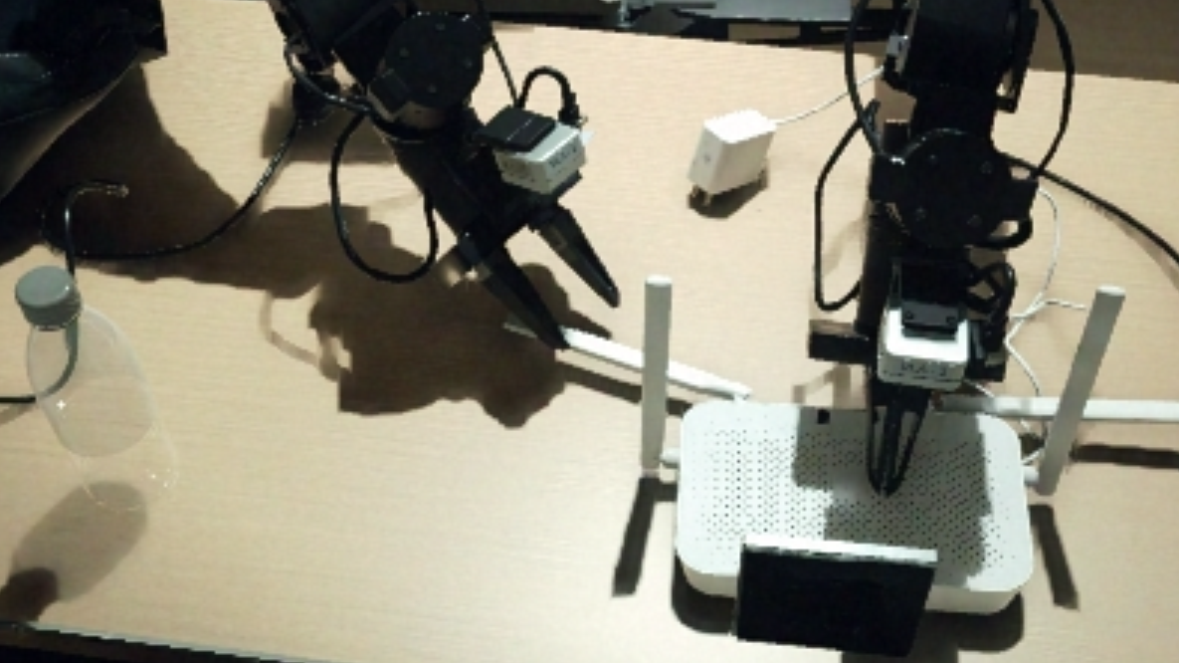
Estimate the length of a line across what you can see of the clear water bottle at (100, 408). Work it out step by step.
Physical size ≈ 5.6 cm
Edges: (54, 432), (148, 384)
Apparent size = √((148 − 54)² + (432 − 384)²) = 106 px
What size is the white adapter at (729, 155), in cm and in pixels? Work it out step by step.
Physical size ≈ 6.3 cm
Edges: (717, 193), (745, 110)
Apparent size = √((745 − 717)² + (193 − 110)²) = 88 px
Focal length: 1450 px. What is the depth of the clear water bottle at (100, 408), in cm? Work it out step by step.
Depth = focal length × physical size / apparent size = 1450 × 5.6 / 106 = 76.6 cm
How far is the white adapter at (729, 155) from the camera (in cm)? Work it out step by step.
Depth = focal length × physical size / apparent size = 1450 × 6.3 / 88 = 103.8 cm
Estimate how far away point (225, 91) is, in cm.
109.2
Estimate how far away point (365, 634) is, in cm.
82.0
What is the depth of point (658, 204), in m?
1.02
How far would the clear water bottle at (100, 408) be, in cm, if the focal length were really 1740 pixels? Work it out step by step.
Depth = focal length × physical size / apparent size = 1740 × 5.6 / 106 = 91.9 cm
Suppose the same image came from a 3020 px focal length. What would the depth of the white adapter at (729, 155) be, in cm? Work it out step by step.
Depth = focal length × physical size / apparent size = 3020 × 6.3 / 88 = 216.2 cm
